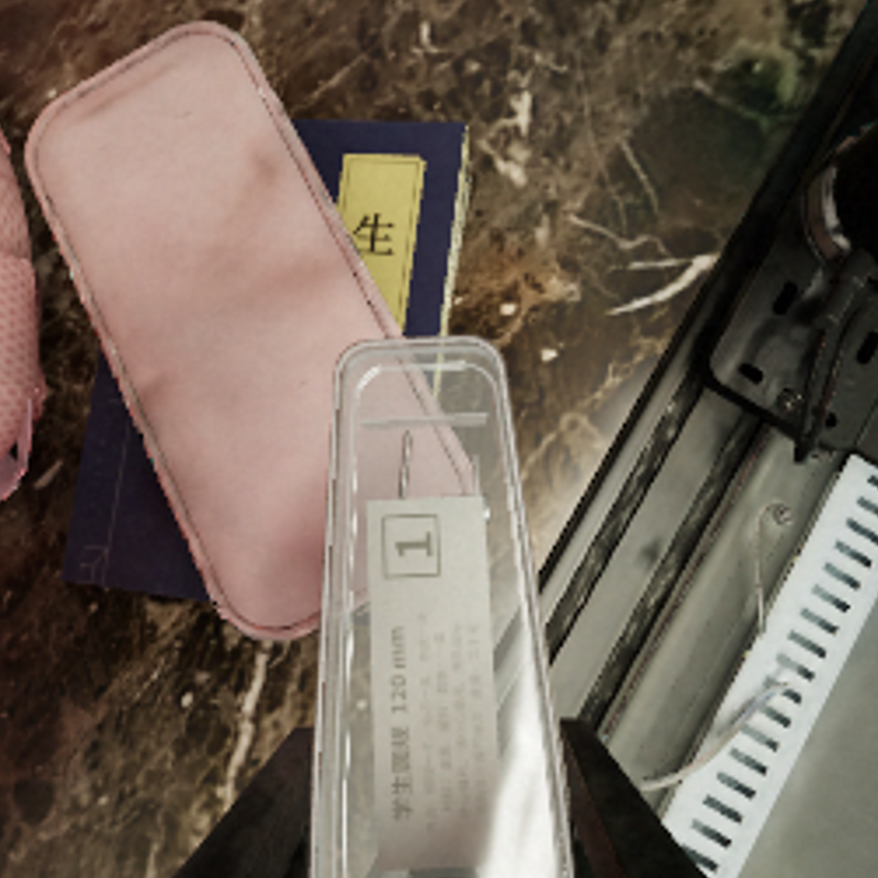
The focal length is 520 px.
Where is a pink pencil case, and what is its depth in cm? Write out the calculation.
Pixel: (190, 316)
Opposite edges: (119, 387), (373, 277)
Apparent size = √((373 − 119)² + (387 − 277)²) = 277 px
Real size ≈ 9.0 cm
Distance from the camera = focal length × real size / apparent size = 520 × 9.0 / 277 = 16.9 cm
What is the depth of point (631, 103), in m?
0.23
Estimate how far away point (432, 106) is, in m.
0.23
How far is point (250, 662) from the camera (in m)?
0.21
